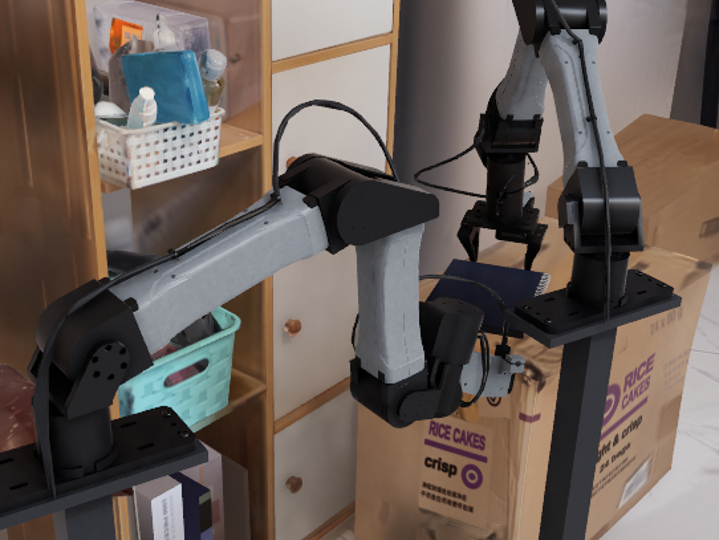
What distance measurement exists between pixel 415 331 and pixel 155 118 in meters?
0.343

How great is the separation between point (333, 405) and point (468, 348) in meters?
0.453

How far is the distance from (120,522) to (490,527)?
0.537 m

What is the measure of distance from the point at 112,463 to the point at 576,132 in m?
0.641

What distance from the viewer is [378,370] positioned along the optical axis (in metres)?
1.074

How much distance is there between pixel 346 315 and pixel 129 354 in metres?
0.681

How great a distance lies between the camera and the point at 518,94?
1437 mm

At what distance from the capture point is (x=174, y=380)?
4.057 ft

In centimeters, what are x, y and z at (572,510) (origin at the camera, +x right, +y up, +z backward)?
(27.0, -30.5, -130.6)

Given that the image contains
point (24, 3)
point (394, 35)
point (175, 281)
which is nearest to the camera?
point (175, 281)

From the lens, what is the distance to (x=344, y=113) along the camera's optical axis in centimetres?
136.3

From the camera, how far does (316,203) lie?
0.926 metres

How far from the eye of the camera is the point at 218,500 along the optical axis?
57.29 inches

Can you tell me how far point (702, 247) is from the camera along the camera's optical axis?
2.574 m

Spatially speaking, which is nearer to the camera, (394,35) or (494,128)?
(394,35)

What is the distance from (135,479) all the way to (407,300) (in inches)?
12.82

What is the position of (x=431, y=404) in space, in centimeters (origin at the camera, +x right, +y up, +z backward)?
(7.8, -14.4, -111.2)

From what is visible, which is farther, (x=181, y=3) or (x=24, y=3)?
(x=181, y=3)

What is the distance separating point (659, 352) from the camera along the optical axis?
1.638 m

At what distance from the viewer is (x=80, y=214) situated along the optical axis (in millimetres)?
1098

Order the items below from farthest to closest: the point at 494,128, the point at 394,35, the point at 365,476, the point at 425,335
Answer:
1. the point at 365,476
2. the point at 494,128
3. the point at 394,35
4. the point at 425,335

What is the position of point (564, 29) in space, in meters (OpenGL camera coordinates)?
(0.247, 0.289, -1.248)

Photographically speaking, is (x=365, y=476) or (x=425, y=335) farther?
(x=365, y=476)
